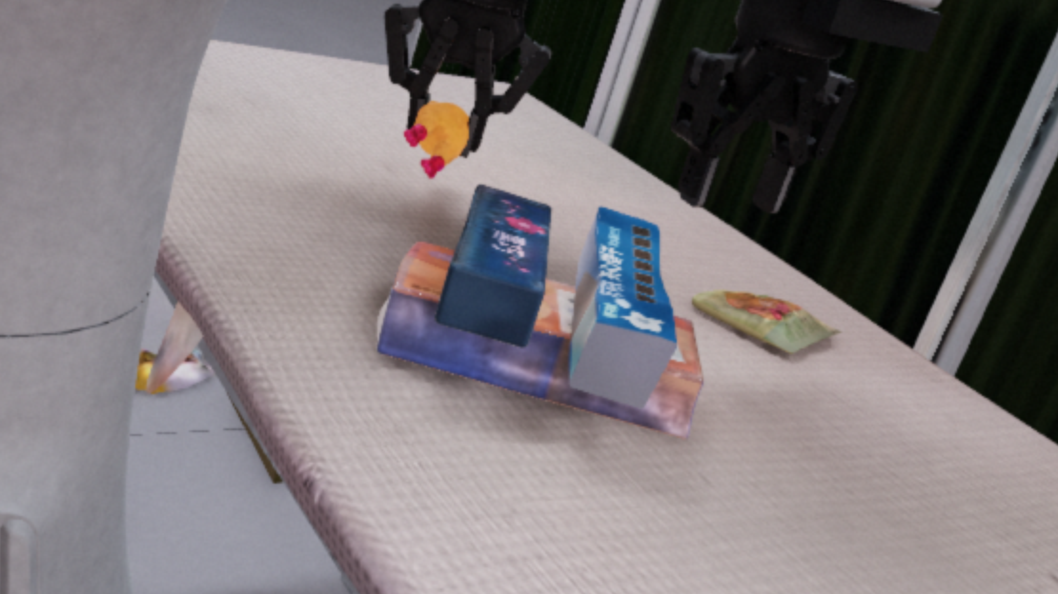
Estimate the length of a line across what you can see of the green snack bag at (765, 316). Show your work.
Actual span ≈ 9.8 cm
Edges: (705, 291), (820, 340)
Apparent span = √((820 - 705)² + (340 - 291)²) = 125 px
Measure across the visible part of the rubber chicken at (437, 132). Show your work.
Actual span ≈ 4.5 cm
Edges: (419, 112), (457, 156)
Apparent span = √((457 - 419)² + (156 - 112)²) = 58 px
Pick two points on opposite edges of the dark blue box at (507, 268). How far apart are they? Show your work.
Actual span ≈ 5.5 cm
Edges: (453, 252), (545, 280)
Apparent span = √((545 - 453)² + (280 - 252)²) = 96 px
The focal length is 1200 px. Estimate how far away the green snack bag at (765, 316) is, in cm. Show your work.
Depth = focal length × actual span / apparent span = 1200 × 9.8 / 125 = 94.1 cm
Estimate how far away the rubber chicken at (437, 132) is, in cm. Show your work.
Depth = focal length × actual span / apparent span = 1200 × 4.5 / 58 = 93.1 cm
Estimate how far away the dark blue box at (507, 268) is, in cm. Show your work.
Depth = focal length × actual span / apparent span = 1200 × 5.5 / 96 = 68.8 cm
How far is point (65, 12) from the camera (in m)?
0.305
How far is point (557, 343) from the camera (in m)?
0.725
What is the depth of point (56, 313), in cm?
35.7
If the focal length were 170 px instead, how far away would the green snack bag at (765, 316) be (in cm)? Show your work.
Depth = focal length × actual span / apparent span = 170 × 9.8 / 125 = 13.3 cm
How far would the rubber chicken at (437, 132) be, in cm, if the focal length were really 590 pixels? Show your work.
Depth = focal length × actual span / apparent span = 590 × 4.5 / 58 = 45.8 cm
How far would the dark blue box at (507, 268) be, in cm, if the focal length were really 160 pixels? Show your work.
Depth = focal length × actual span / apparent span = 160 × 5.5 / 96 = 9.2 cm
